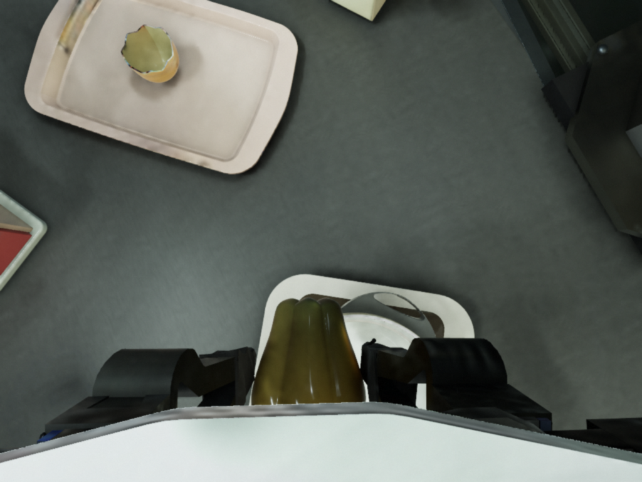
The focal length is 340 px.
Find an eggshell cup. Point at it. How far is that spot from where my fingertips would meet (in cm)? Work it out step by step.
Where the fingertips would meet: at (308, 362), depth: about 15.8 cm
Eggshell cup: at (161, 56), depth: about 30.9 cm
Ahead = object depth - fingertip depth = 30.9 - 15.8 = 15.1 cm
Right of the fingertips: about -14.0 cm
Down from the fingertips: about -22.5 cm
Total distance = sqrt(ahead^2 + right^2 + down^2) = sqrt(15.1^2 + (-14.0)^2 + (-22.5)^2) = 30.5 cm
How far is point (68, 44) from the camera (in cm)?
31.1
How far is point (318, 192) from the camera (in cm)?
30.2
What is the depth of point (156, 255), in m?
0.30
